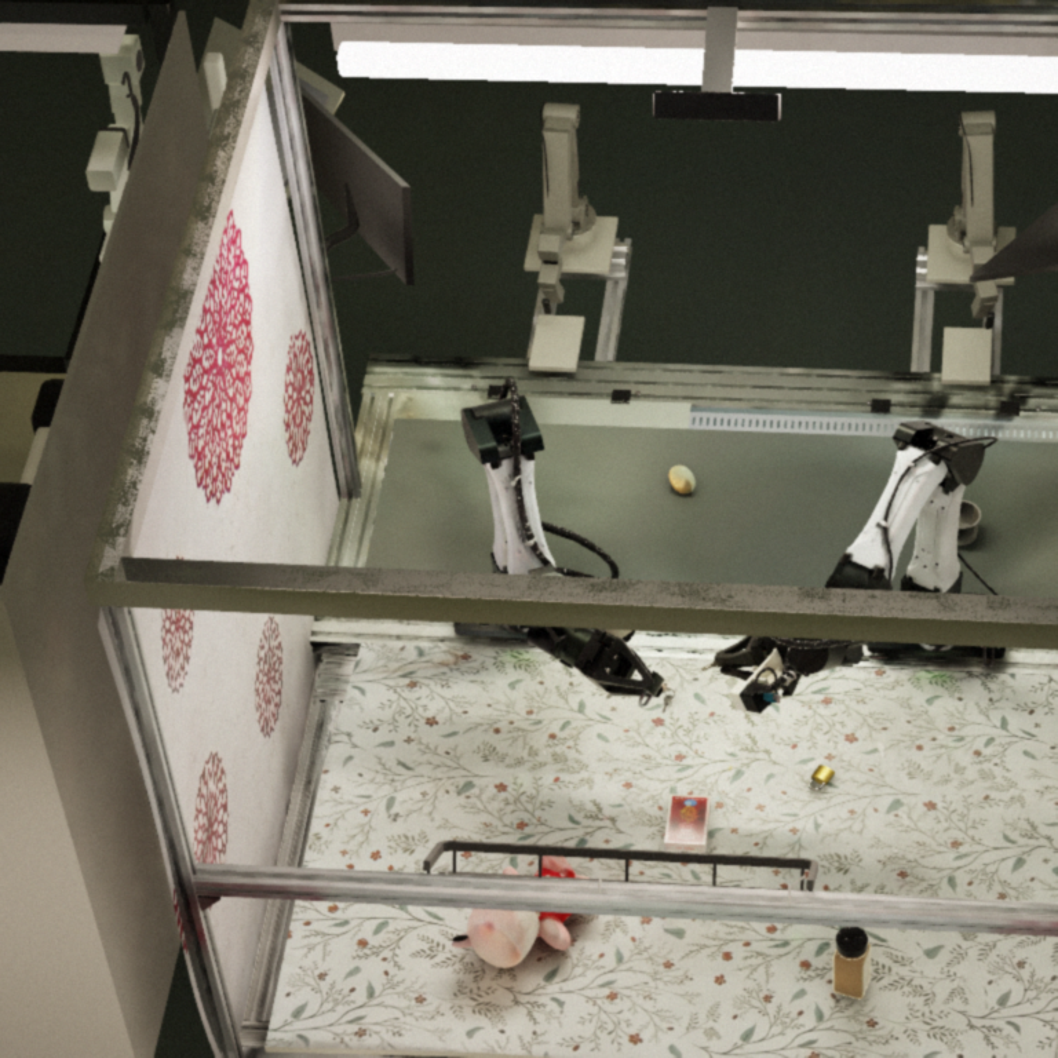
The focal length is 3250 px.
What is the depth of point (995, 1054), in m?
4.274
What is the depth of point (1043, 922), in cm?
389.5
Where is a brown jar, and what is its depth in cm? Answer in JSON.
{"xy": [852, 981], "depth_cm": 431.9}
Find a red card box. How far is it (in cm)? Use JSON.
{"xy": [692, 823], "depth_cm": 454.4}
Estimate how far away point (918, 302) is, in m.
5.251
